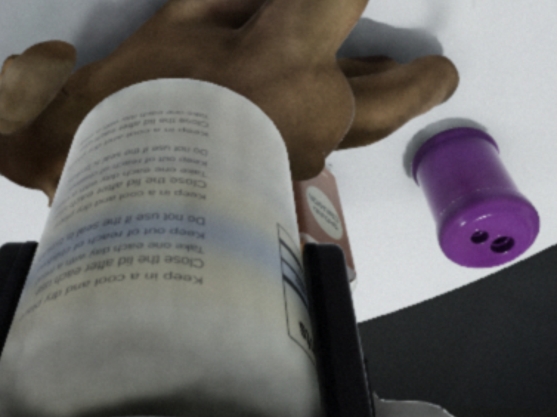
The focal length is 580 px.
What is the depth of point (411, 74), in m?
0.238
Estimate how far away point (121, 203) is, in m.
0.084
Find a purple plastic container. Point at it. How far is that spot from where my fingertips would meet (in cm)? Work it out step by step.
Where the fingertips would meet: pixel (176, 269), depth ~ 10.6 cm
Purple plastic container: pixel (452, 156), depth ~ 28.7 cm
Forward = object depth - fingertip depth = 28.7 - 10.6 = 18.1 cm
Right of the fingertips ~ 11.7 cm
Down from the fingertips ~ -2.1 cm
Straight-line distance = sqrt(forward**2 + right**2 + down**2) = sqrt(18.1**2 + 11.7**2 + (-2.1)**2) = 21.7 cm
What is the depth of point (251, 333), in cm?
7.1
